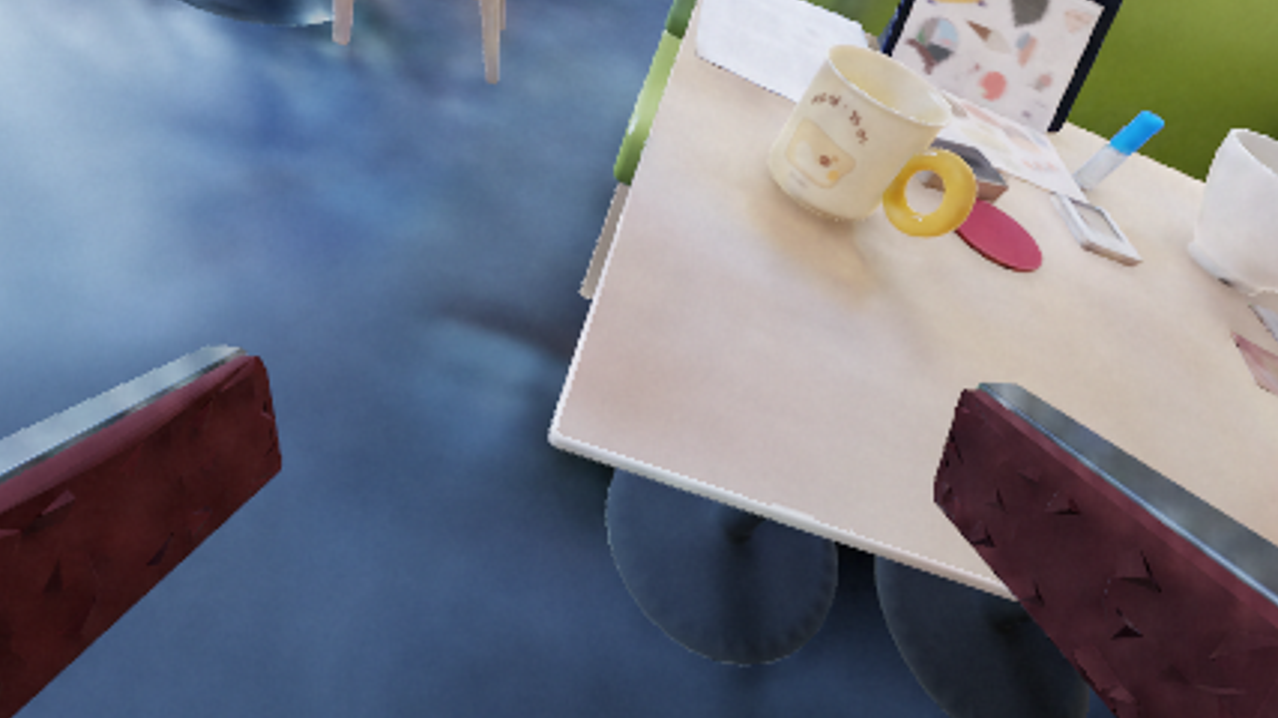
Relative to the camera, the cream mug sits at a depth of 38.3 centimetres.
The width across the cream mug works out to 13.7 centimetres.
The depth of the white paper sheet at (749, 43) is 58.4 centimetres.
